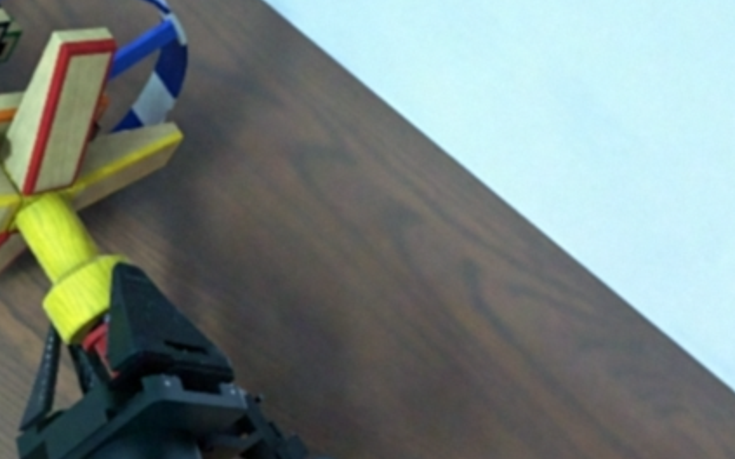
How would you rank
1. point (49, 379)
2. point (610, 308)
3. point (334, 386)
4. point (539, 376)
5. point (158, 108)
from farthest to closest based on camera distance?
point (610, 308) → point (539, 376) → point (334, 386) → point (158, 108) → point (49, 379)

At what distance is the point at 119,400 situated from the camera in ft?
1.337

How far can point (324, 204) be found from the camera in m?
0.690

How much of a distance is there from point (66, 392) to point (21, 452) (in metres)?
0.154

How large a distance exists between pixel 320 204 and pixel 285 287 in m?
0.077

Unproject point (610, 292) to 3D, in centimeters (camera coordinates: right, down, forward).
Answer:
(20.7, 5.4, 74.5)

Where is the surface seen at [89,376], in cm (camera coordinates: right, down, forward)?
(-15.5, 8.2, 47.6)

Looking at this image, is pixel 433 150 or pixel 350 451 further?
pixel 433 150

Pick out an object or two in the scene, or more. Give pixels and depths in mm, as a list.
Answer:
- red-bordered wedge (44, 139): 438 mm
- wooden toy (65, 235): 468 mm

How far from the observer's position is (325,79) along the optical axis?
73.3 centimetres

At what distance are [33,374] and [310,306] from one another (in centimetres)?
20.2

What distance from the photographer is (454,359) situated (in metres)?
0.677

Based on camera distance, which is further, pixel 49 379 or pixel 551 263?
pixel 551 263

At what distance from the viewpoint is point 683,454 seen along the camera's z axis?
0.711 metres

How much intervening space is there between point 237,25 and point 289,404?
320 mm

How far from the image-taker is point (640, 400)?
2.350 ft

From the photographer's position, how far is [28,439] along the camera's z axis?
42.7cm

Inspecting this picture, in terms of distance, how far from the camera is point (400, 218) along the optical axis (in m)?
0.707
